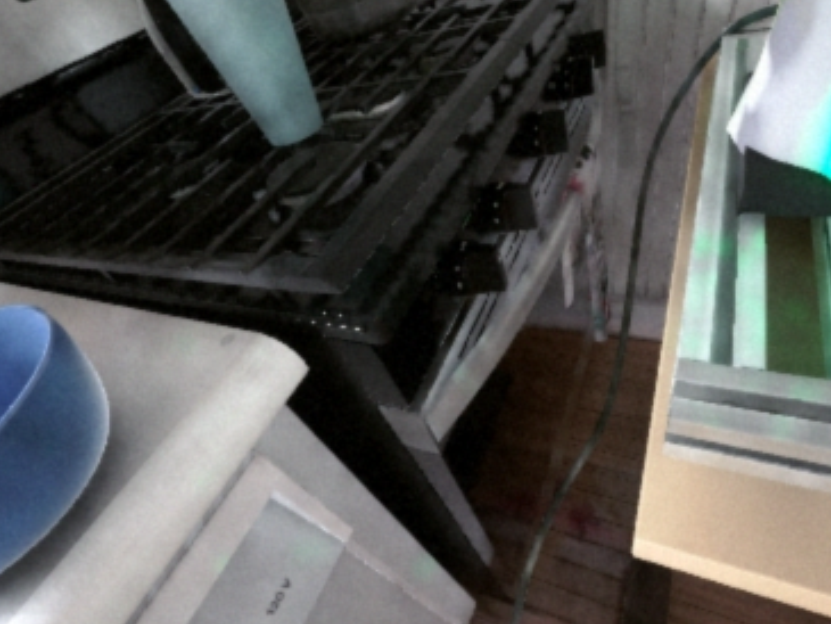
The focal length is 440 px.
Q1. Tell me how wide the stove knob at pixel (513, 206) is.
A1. 53 mm

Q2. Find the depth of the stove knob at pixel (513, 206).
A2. 432 mm

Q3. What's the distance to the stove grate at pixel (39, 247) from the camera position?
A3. 403 mm

